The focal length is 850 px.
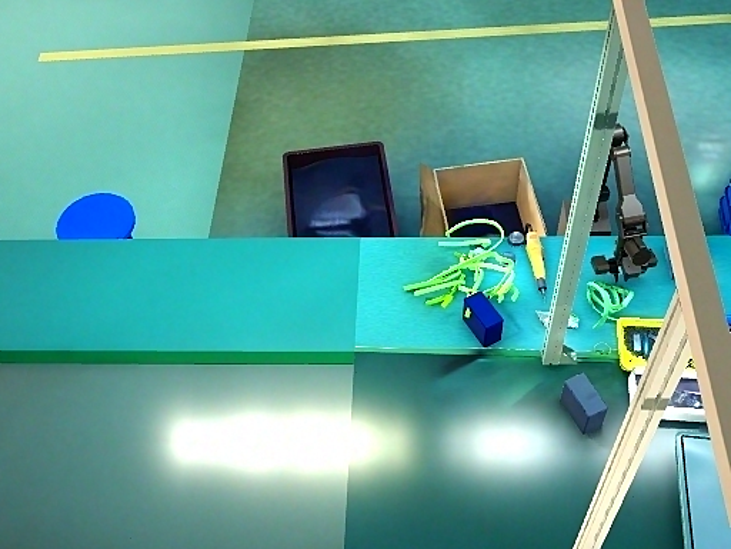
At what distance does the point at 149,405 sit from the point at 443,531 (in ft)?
3.018

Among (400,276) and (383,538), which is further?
(400,276)

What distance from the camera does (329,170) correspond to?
11.463 feet

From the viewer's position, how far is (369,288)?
2680 millimetres

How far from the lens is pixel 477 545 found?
7.142ft

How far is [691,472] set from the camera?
2.198 m

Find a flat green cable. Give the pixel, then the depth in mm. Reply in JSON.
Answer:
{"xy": [614, 289], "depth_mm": 2596}

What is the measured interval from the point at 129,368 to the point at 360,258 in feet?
2.607

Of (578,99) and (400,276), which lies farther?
(578,99)

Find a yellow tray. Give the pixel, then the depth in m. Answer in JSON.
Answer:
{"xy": [628, 365], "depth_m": 2.457}

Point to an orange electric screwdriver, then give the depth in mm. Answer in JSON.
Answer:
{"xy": [533, 236], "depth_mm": 2716}

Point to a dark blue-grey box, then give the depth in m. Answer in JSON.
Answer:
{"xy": [580, 406], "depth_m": 2.285}

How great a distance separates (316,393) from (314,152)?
134.9 cm

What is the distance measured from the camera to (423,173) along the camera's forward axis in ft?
10.962

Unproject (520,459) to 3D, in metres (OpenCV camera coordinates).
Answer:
(0.420, 0.502, 2.310)

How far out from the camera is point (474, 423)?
238.2cm

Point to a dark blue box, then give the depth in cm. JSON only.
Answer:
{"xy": [487, 333], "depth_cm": 246.1}

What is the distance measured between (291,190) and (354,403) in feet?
4.354

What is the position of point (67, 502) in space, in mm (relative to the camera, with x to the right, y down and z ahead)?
(-809, 618, 2312)

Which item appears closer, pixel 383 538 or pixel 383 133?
pixel 383 538

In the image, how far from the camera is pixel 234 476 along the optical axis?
2328mm

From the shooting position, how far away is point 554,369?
8.106 ft
